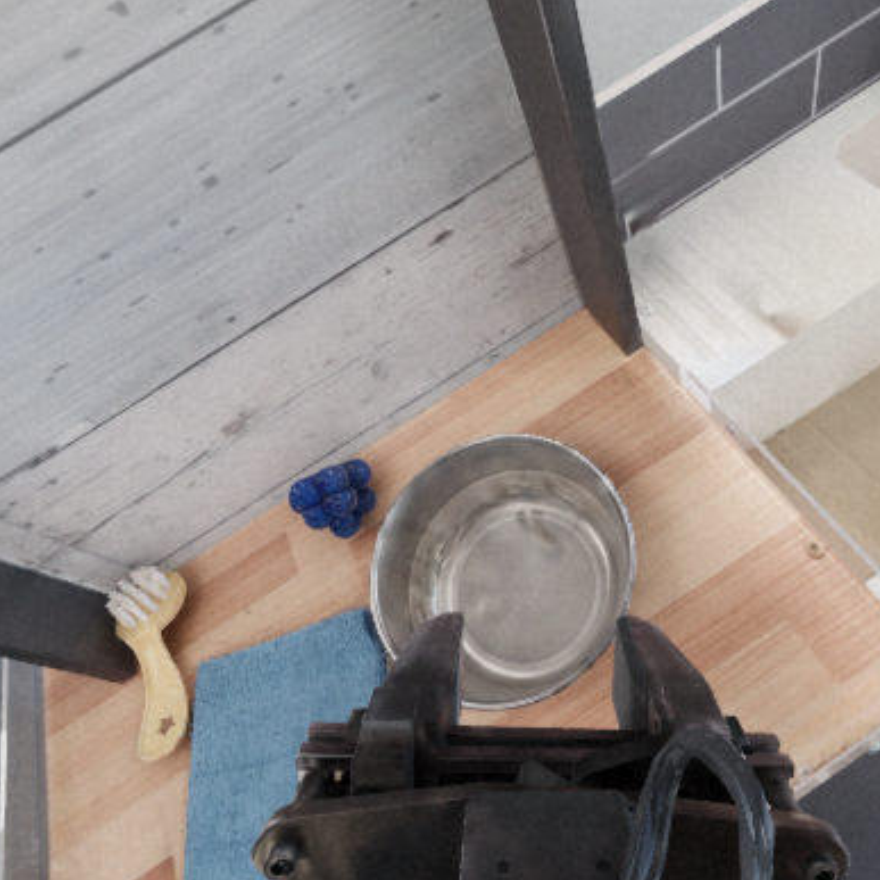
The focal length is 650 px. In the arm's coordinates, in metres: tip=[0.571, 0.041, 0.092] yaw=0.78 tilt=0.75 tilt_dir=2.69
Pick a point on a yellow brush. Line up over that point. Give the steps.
Yellow brush: pixel (169, 587)
Going straight down, the gripper lands at: (614, 704)
Error right in the image ≈ -0.239 m
Error up in the image ≈ 0.064 m
Image right, in the arm's axes = (cos(yaw), sin(yaw)) = (cos(0.78), sin(0.78)) = (0.711, 0.703)
Image up, in the arm's axes = (-sin(yaw), cos(yaw)) = (-0.703, 0.711)
Move = error right · image right + error up · image up = -0.239 · (0.711, 0.703) + 0.064 · (-0.703, 0.711) = (-0.215, -0.123) m
Target = tip + move = (0.571, 0.041) + (-0.215, -0.123) = (0.356, -0.082) m
Length of the move = √((-0.215)² + (-0.123)²) = 0.248 m
Lined up before moving (within 0.02 m)? 0.248 ≥ 0.02, so no
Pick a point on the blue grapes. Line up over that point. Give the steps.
Blue grapes: pixel (324, 492)
Going straight down, the gripper lands at: (614, 704)
Error right in the image ≈ -0.136 m
Error up in the image ≈ 0.100 m
Image right, in the arm's axes = (cos(yaw), sin(yaw)) = (cos(0.78), sin(0.78)) = (0.711, 0.703)
Image up, in the arm's axes = (-sin(yaw), cos(yaw)) = (-0.703, 0.711)
Move = error right · image right + error up · image up = -0.136 · (0.711, 0.703) + 0.100 · (-0.703, 0.711) = (-0.167, -0.025) m
Target = tip + move = (0.571, 0.041) + (-0.167, -0.025) = (0.404, 0.016) m
Length of the move = √((-0.167)² + (-0.025)²) = 0.169 m
Lined up before moving (within 0.02 m)? 0.169 ≥ 0.02, so no
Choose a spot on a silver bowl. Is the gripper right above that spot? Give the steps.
Silver bowl: pixel (492, 560)
Going straight down, the gripper lands at: (614, 704)
Error right in the image ≈ -0.055 m
Error up in the image ≈ 0.067 m
Image right, in the arm's axes = (cos(yaw), sin(yaw)) = (cos(0.78), sin(0.78)) = (0.711, 0.703)
Image up, in the arm's axes = (-sin(yaw), cos(yaw)) = (-0.703, 0.711)
Move = error right · image right + error up · image up = -0.055 · (0.711, 0.703) + 0.067 · (-0.703, 0.711) = (-0.086, 0.009) m
Target = tip + move = (0.571, 0.041) + (-0.086, 0.009) = (0.485, 0.050) m
Length of the move = √((-0.086)² + 0.009²) = 0.086 m
Lined up (within 0.02 m)? 0.086 ≥ 0.02, so no
